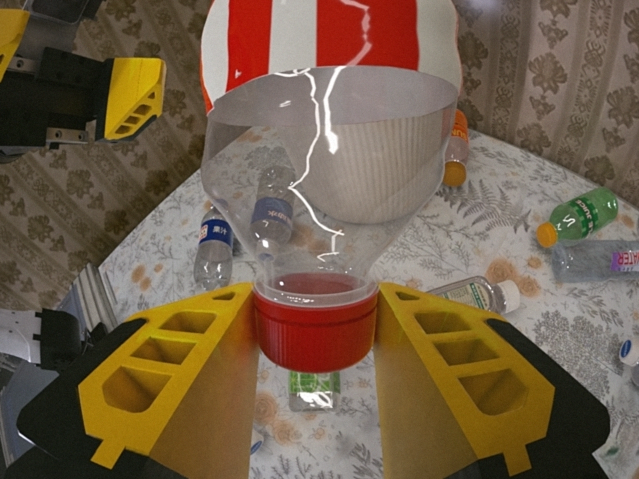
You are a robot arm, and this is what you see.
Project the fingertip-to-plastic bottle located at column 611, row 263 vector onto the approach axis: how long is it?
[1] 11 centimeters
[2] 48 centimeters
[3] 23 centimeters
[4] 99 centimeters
1

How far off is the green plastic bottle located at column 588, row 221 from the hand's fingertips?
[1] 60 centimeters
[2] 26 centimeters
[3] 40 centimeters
3

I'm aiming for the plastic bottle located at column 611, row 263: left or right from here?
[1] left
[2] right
2

